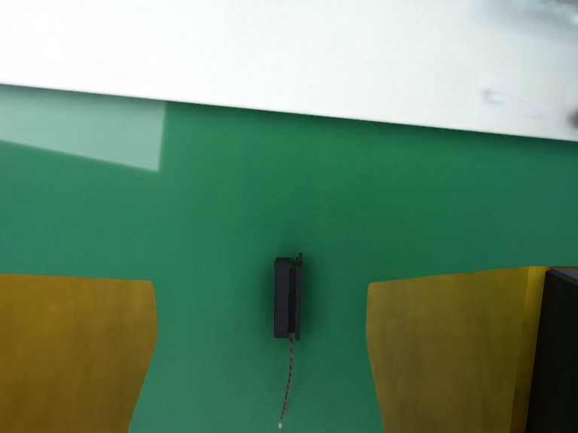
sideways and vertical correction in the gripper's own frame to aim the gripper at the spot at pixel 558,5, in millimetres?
right 80 millimetres and up 77 millimetres
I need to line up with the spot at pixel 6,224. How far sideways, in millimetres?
left 89 millimetres
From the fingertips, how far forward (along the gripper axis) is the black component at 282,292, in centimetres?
3.6 centimetres
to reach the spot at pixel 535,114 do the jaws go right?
yes
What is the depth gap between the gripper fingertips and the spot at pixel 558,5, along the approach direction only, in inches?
1.2 inches
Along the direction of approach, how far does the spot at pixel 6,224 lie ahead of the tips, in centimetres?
4.5 centimetres
